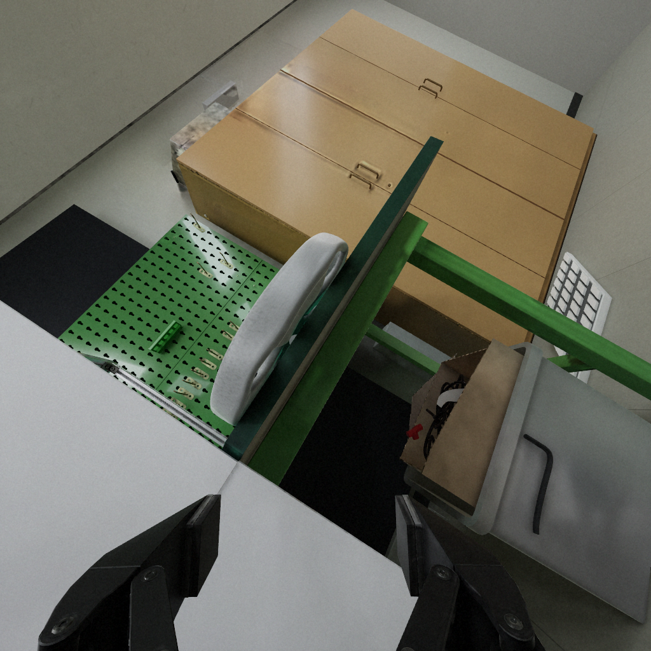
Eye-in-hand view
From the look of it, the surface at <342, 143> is 144.2 cm from the camera.
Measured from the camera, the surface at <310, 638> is 24.0 cm away.
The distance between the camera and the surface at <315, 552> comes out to 25.9 cm.
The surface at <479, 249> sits 131.2 cm from the camera.
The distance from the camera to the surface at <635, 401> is 70.2 cm.
